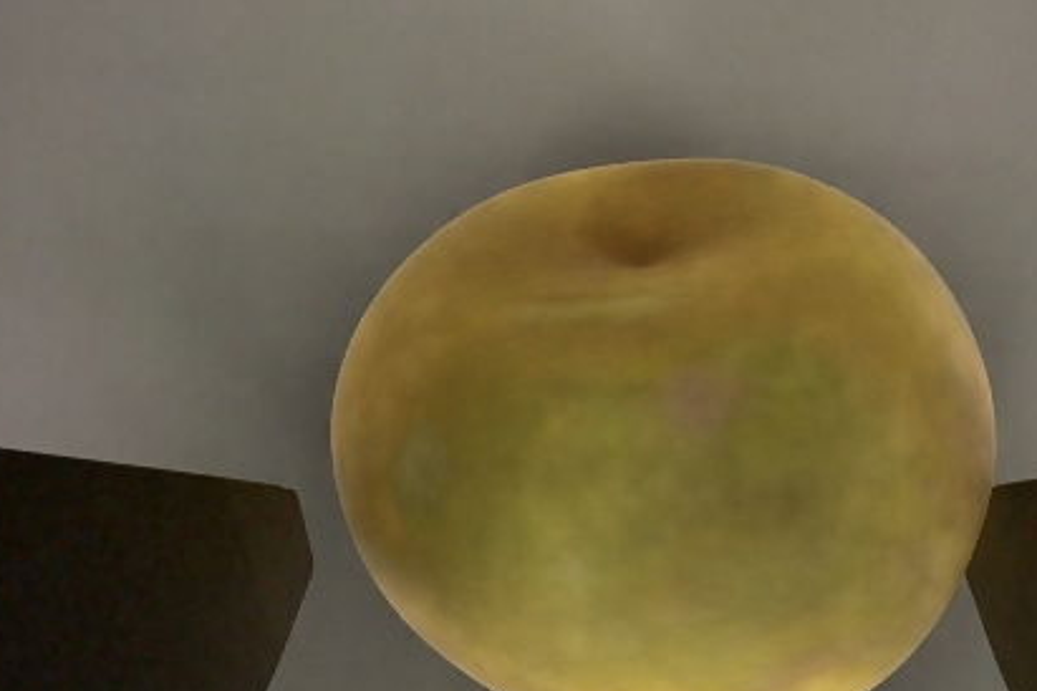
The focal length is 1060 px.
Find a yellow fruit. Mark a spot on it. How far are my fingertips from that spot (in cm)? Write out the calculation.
Where the fingertips would meet: at (638, 524), depth ≈ 11.7 cm
Yellow fruit: at (796, 487), depth ≈ 8.9 cm
Forward = object depth - fingertip depth = 8.9 - 11.7 = -2.8 cm
Right of the fingertips ≈ 1.4 cm
Down from the fingertips ≈ -0.7 cm
Straight-line distance = sqrt(forward^2 + right^2 + down^2) = sqrt((-2.8)^2 + 1.4^2 + (-0.7)^2) = 3.2 cm
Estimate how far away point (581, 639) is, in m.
0.09
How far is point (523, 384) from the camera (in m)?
0.09
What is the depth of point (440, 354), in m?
0.10
